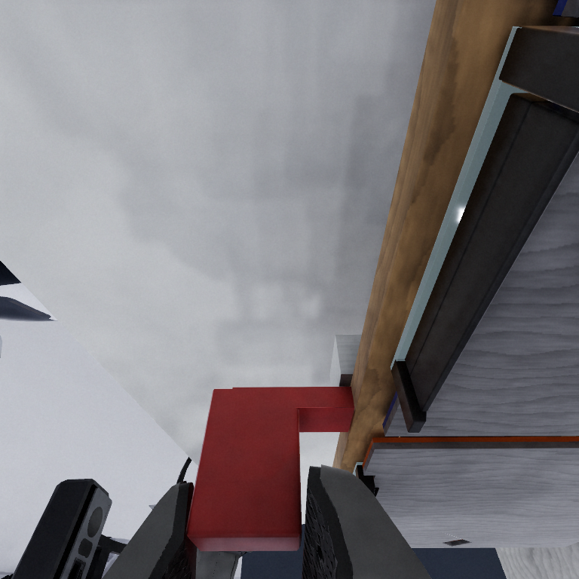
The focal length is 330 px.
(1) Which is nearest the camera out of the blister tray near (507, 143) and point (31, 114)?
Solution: Closer: the blister tray near (507, 143)
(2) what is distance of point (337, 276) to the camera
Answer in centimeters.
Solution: It's about 15.8 centimetres away.
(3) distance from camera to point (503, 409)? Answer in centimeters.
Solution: Roughly 8.1 centimetres from the viewpoint.
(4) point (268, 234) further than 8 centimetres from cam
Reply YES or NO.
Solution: YES.
